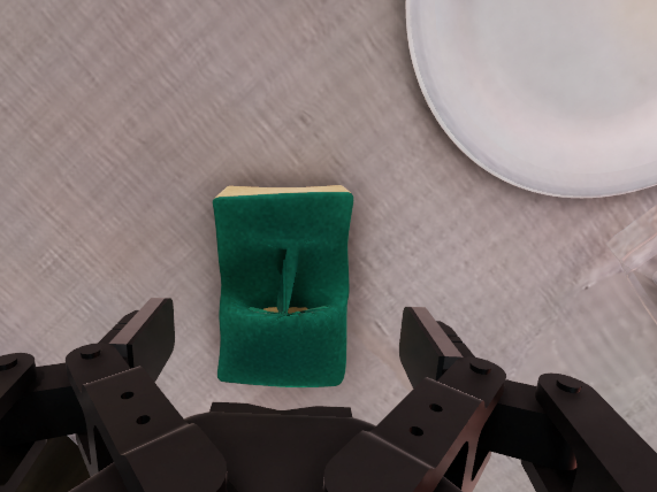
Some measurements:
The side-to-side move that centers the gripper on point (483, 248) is 10.0 cm to the right.
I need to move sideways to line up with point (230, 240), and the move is 2.6 cm to the left.
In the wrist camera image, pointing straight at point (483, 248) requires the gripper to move up.
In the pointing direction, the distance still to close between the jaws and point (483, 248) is 5.9 cm.
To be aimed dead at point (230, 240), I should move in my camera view up.
